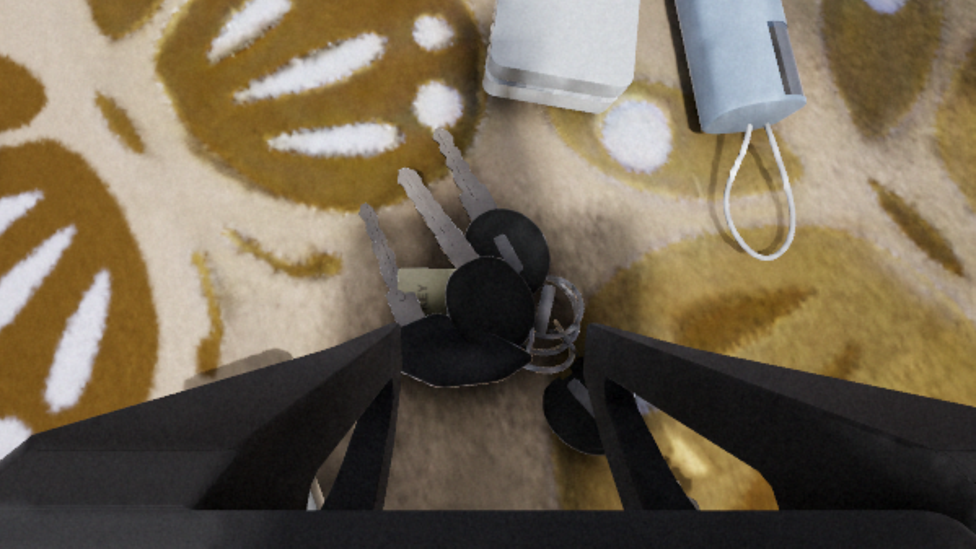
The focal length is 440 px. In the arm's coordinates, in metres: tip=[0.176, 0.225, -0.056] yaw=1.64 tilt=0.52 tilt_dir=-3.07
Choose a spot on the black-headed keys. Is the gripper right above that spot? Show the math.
Black-headed keys: pixel (478, 298)
Going straight down, the gripper lands at: (486, 345)
Offset right in the image: about -0.002 m
Offset up in the image: about 0.013 m
Image right, in the arm's axes = (cos(yaw), sin(yaw)) = (cos(1.64), sin(1.64)) = (-0.069, 0.998)
Image up, in the arm's axes = (-sin(yaw), cos(yaw)) = (-0.998, -0.069)
Move = offset right * image right + offset up * image up = -0.002 * (-0.069, 0.998) + 0.013 * (-0.998, -0.069) = (-0.013, -0.003) m
New position = tip + move = (0.176, 0.225) + (-0.013, -0.003) = (0.163, 0.222) m
Distance to move = sqrt((-0.013)^2 + (-0.003)^2) = 0.013 m
Lined up (within 0.02 m)? 0.013 < 0.02, so yes
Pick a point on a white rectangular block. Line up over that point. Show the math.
White rectangular block: pixel (574, 15)
Going straight down, the gripper lands at: (486, 345)
Offset right in the image: about 0.032 m
Offset up in the image: about 0.108 m
Image right, in the arm's axes = (cos(yaw), sin(yaw)) = (cos(1.64), sin(1.64)) = (-0.069, 0.998)
Image up, in the arm's axes = (-sin(yaw), cos(yaw)) = (-0.998, -0.069)
Move = offset right * image right + offset up * image up = 0.032 * (-0.069, 0.998) + 0.108 * (-0.998, -0.069) = (-0.110, 0.024) m
New position = tip + move = (0.176, 0.225) + (-0.110, 0.024) = (0.066, 0.249) m
Distance to move = sqrt((-0.110)^2 + 0.024^2) = 0.113 m
Lined up before moving (within 0.02 m)? 0.113 >= 0.02, so no
